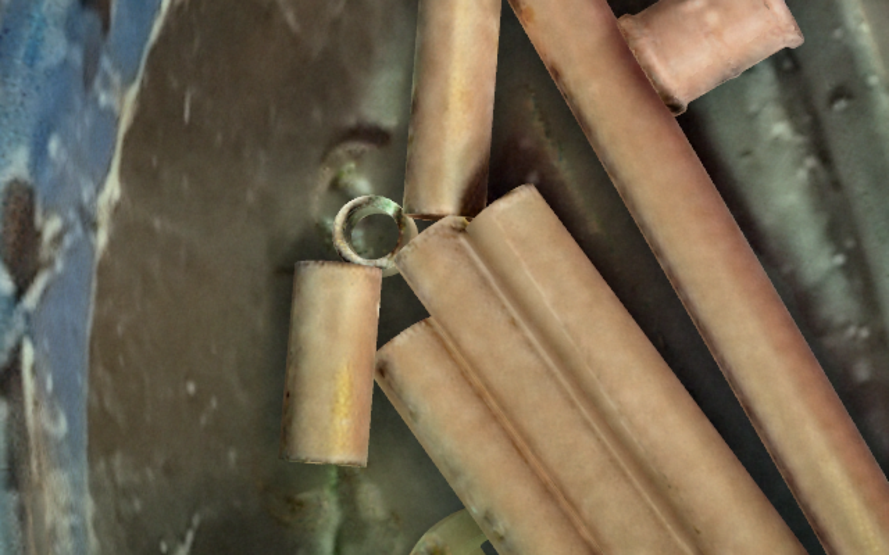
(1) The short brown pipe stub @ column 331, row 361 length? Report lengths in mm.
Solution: 45mm
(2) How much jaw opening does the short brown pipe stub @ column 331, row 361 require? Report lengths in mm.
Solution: 20mm
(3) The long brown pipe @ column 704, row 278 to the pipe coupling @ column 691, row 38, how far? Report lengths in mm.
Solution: 53mm
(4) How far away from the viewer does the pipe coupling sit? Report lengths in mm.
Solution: 406mm
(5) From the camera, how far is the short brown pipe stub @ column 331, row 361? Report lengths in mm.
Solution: 412mm
